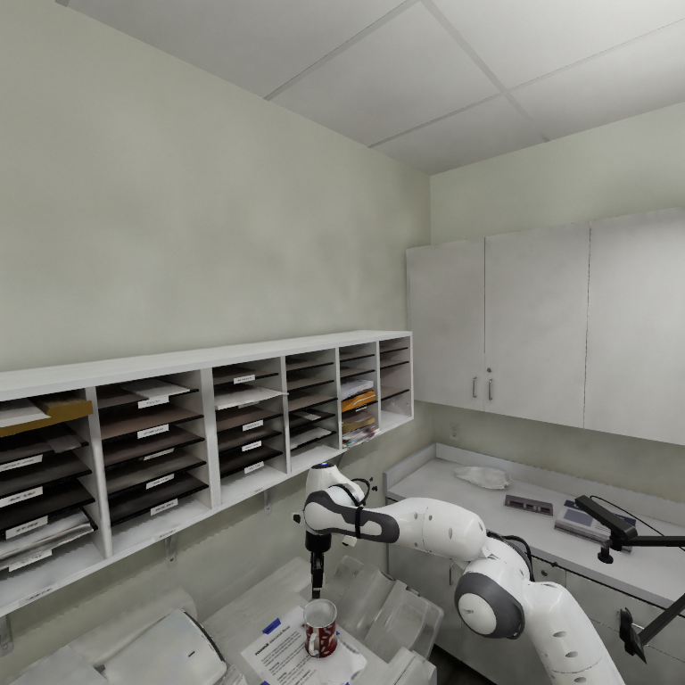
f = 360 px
Measured point to point, point (432, 433) and the mail at (240, 396) are 1.8 meters apart.
The distance of the white bag at (479, 476) from point (573, 405) is about 0.7 meters.
Depth-wise, of the mail at (240, 396) and the dark rectangular block at (537, 507), the nearer is the mail.
